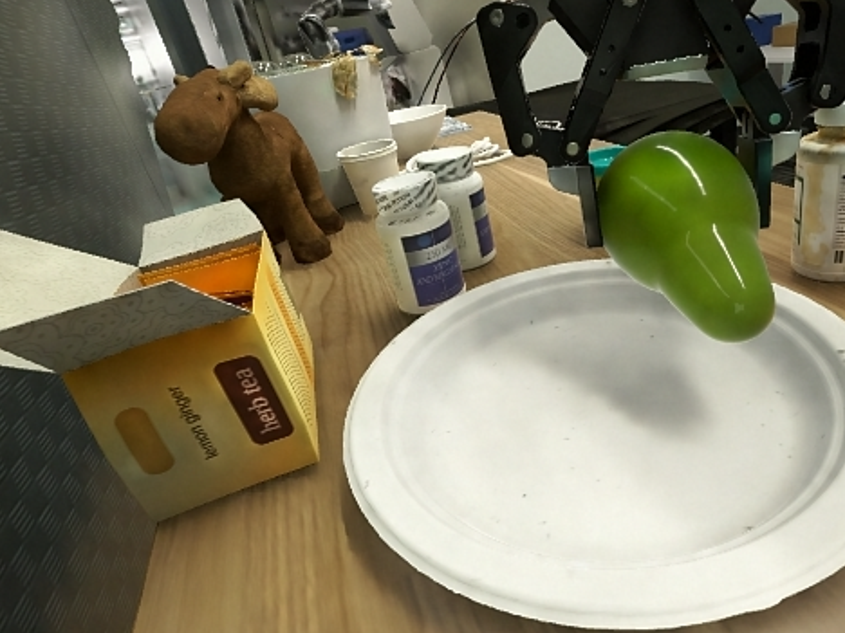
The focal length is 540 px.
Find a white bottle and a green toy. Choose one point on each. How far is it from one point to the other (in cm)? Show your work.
White bottle: pixel (417, 238), depth ~ 32.1 cm
Green toy: pixel (668, 226), depth ~ 20.1 cm
Difference in the image plane ~ 10.8 cm
Depth difference = 32.1 - 20.1 = 12.0 cm
Straight-line distance = sqrt(difference in the image plane**2 + depth difference**2) = sqrt(10.8**2 + 12.0**2) = 16.1 cm
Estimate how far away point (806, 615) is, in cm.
15.1
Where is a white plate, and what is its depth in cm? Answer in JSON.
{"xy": [461, 437], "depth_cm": 23.7}
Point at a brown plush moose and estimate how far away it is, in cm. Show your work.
Location: (297, 202)
Edges: (175, 75), (334, 232)
Size in the image = sqrt((334 - 175)**2 + (232 - 75)**2) = 223 px
Actual size ~ 18.2 cm
Depth = focal length * actual size / size in the image = 540 * 18.2 / 223 = 44.1 cm
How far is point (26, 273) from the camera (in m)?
0.239
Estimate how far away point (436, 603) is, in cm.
17.4
